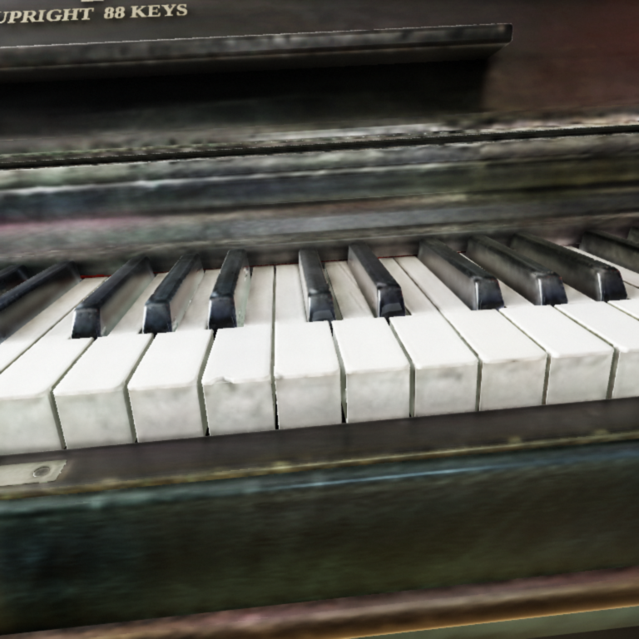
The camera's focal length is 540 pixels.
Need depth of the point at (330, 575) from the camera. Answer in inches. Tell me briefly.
Somewhere near 6.9 inches.
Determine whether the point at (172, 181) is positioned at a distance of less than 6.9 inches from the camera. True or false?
false
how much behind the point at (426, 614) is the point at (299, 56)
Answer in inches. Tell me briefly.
Just about 4.0 inches.
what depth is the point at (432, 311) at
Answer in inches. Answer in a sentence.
The depth is 8.9 inches.
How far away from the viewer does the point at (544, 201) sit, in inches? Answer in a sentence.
The camera is 12.4 inches from the point at (544, 201).
